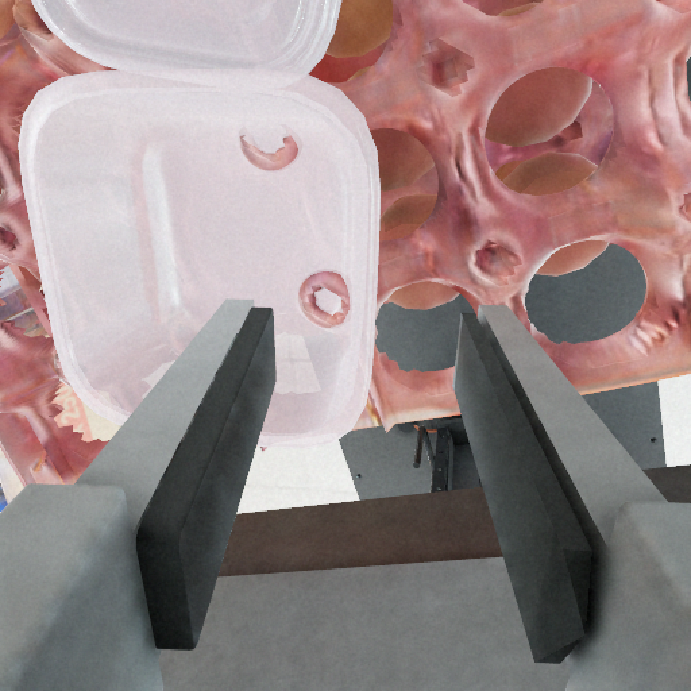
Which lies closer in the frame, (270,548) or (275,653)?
(275,653)

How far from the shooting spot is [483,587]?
22.0cm

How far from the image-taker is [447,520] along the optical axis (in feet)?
0.877

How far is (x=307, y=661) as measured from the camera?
212 millimetres

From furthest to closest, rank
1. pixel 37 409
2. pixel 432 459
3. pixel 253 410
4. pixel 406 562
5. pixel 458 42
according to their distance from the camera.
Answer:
pixel 432 459 → pixel 406 562 → pixel 37 409 → pixel 458 42 → pixel 253 410

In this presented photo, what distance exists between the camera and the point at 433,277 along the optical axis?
0.160m

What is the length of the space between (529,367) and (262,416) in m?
0.034

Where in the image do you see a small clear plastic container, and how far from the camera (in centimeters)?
(146,281), 15.3 centimeters

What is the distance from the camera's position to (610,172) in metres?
0.147

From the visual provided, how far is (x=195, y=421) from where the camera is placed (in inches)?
2.01

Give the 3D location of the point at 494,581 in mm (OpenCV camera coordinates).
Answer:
(61, 96, 221)

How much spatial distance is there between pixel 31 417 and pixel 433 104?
19.1cm

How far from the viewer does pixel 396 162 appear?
176 mm

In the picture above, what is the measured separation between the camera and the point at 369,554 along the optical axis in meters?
0.262

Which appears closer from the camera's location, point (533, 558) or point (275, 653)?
point (533, 558)

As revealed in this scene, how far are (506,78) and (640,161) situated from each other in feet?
0.131

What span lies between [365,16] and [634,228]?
0.330ft

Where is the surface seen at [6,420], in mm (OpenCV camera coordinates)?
(-144, 32, 231)
